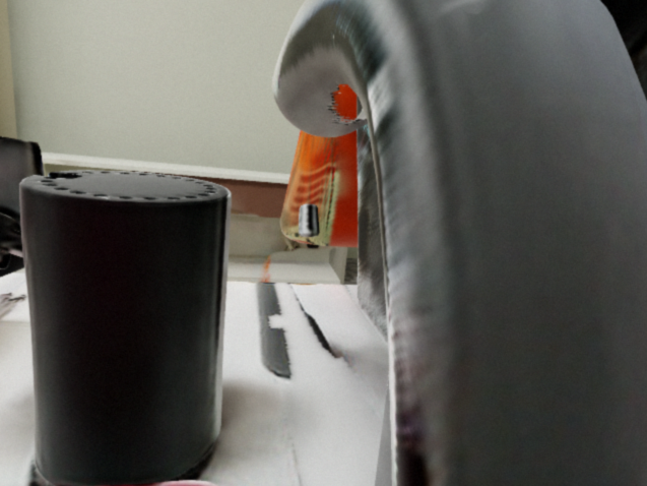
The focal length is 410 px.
The distance of the black cylinder near (137, 368) from the spot at pixel (146, 195) is about 3.8cm.
Depth comparison of the spot at pixel (174, 335) and the spot at pixel (330, 64): the farther is the spot at pixel (174, 335).
The segment joining the spot at pixel (132, 314) and the spot at pixel (330, 64) has a length of 6.4cm.
